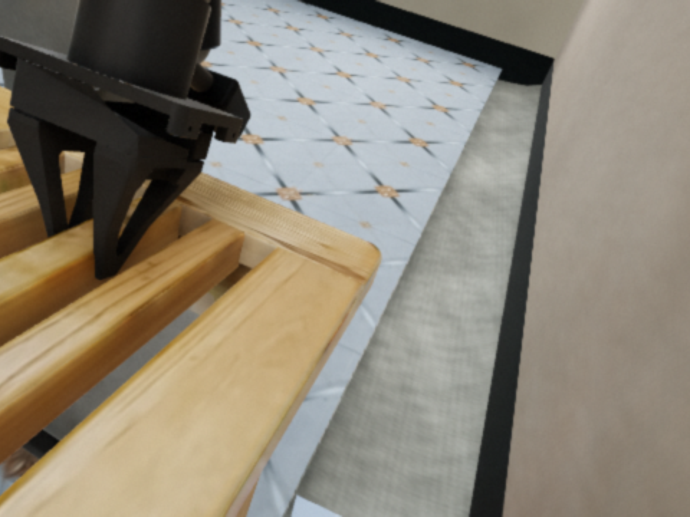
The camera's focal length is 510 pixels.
Check which of the surface at [59, 286] and the surface at [393, 455] is farther from the camera. Answer in a sentence.
It's the surface at [393, 455].
Check which of the surface at [582, 221] and the surface at [623, 461] is farther from the camera. Answer in a sentence.
It's the surface at [582, 221].
Check which of the surface at [367, 474] and the surface at [686, 411] is farther from the camera. Answer in a sentence.
It's the surface at [367, 474].
